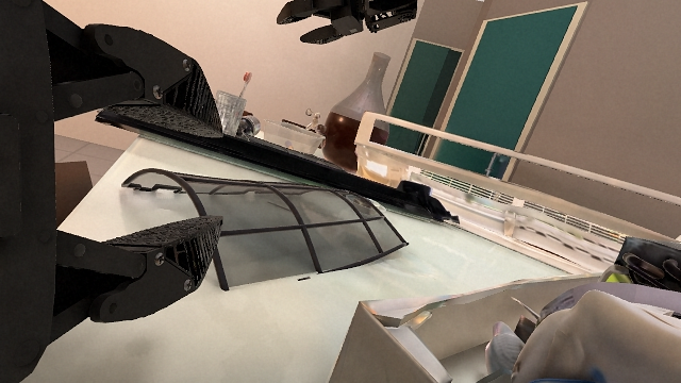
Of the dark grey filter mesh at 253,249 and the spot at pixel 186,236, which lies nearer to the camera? the spot at pixel 186,236
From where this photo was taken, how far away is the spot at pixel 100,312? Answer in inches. around 3.8 inches
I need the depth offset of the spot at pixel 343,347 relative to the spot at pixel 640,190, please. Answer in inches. around -20.6 inches
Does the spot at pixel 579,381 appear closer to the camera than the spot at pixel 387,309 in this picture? yes
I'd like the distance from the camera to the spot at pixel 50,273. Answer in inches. around 2.6 inches
